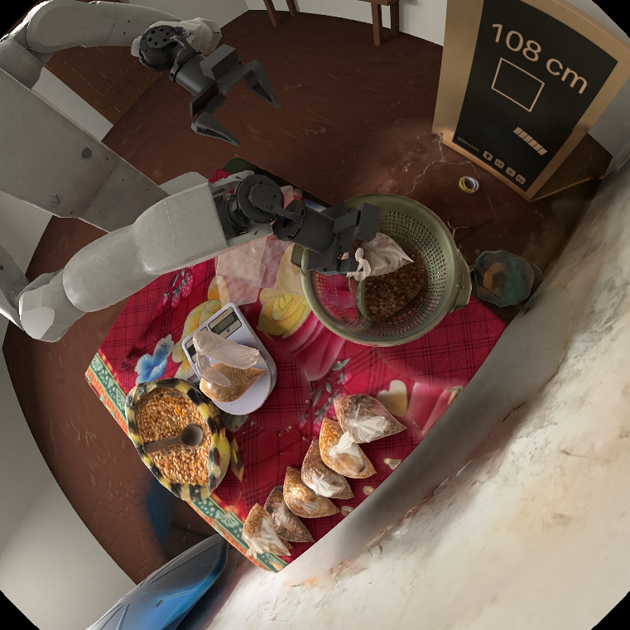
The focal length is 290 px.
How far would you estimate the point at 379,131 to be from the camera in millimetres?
1352

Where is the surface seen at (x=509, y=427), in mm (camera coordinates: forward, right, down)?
(529, 451, 262)

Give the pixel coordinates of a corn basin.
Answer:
(180, 407)

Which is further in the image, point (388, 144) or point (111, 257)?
point (388, 144)

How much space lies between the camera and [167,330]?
64.3 cm

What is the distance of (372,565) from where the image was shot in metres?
0.446

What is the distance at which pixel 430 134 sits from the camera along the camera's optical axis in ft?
4.245

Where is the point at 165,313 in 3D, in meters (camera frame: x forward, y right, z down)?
(0.649, -0.371, -0.004)

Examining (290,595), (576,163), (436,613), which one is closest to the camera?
(436,613)

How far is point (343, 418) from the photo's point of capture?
46.3 cm

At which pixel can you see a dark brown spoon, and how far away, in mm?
(188, 436), 550 mm

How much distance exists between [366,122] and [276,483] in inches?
67.52

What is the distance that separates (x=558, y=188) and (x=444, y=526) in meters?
1.747

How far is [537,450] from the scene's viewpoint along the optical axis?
0.381 m

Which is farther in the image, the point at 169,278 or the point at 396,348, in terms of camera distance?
the point at 169,278

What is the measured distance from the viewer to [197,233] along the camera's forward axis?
323 millimetres

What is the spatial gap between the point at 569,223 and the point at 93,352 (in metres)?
3.029

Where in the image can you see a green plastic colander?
(386, 300)

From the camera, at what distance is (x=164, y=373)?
0.623 metres

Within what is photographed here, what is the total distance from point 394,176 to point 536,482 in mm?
1383
